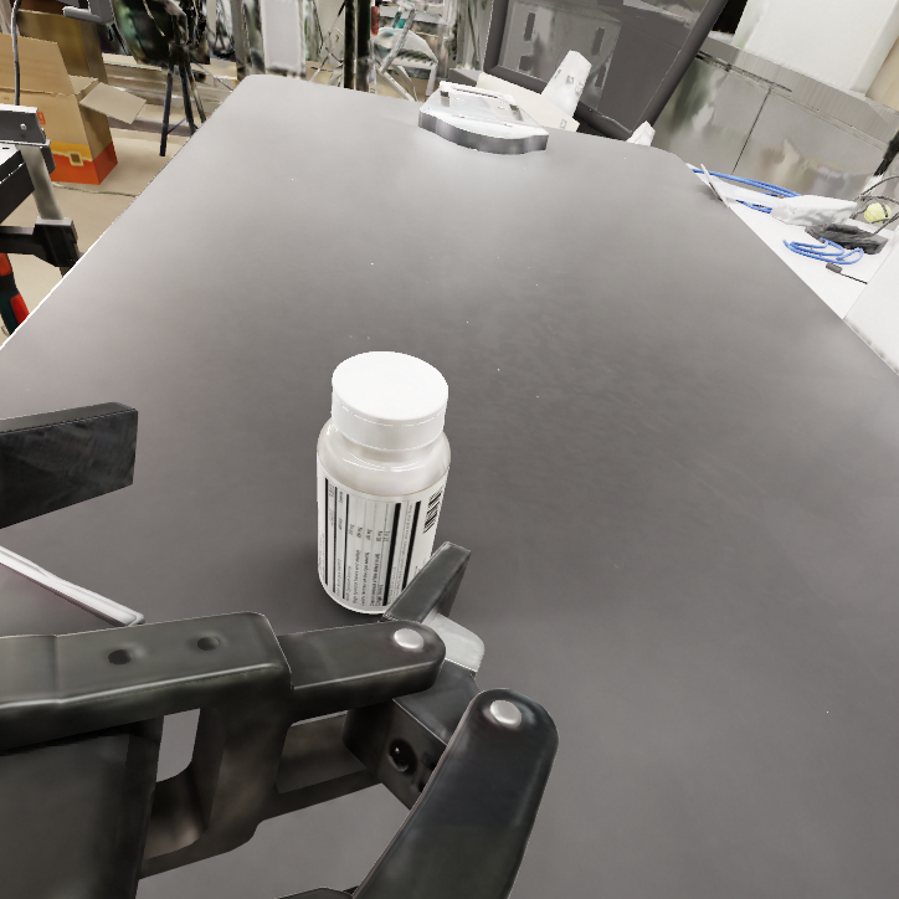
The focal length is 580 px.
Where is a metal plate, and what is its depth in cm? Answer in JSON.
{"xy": [489, 124], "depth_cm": 80.5}
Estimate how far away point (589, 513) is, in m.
0.327
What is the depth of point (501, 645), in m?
0.258
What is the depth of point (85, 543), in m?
0.258
